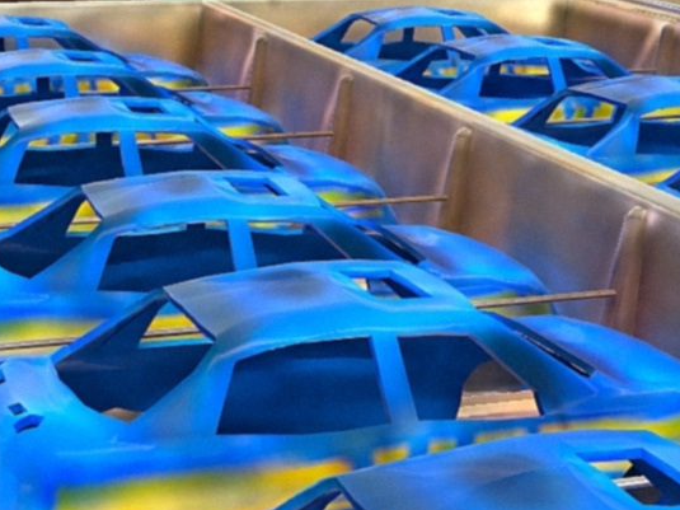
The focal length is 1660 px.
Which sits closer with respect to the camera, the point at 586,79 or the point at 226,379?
the point at 226,379

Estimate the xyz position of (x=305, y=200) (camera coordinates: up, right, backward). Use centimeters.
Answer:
(1.0, -0.7, -31.5)

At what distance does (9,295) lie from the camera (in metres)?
0.295

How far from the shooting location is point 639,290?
313mm

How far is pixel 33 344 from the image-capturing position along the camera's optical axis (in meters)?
0.278

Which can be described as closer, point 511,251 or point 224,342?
point 224,342

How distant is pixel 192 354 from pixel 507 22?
0.391m

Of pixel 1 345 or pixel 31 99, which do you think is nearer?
pixel 1 345

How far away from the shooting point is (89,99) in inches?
15.67

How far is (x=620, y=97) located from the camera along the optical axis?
43.3 centimetres

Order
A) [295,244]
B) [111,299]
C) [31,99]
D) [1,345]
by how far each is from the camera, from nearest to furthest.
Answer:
1. [1,345]
2. [111,299]
3. [295,244]
4. [31,99]

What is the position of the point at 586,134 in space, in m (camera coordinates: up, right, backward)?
(0.034, 0.070, -0.470)

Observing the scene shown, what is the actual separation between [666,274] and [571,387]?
5.8 cm

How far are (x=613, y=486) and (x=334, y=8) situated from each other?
1.476ft

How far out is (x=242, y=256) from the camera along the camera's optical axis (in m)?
0.304

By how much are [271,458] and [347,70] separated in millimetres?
240

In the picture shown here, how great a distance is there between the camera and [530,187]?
355mm

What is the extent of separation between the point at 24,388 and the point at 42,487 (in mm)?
22

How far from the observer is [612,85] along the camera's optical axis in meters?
0.443

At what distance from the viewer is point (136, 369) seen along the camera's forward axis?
273 millimetres

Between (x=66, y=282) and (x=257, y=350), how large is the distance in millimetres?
71

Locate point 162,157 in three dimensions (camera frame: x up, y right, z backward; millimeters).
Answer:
(25, -46, -432)

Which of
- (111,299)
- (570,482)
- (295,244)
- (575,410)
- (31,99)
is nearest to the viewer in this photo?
(570,482)
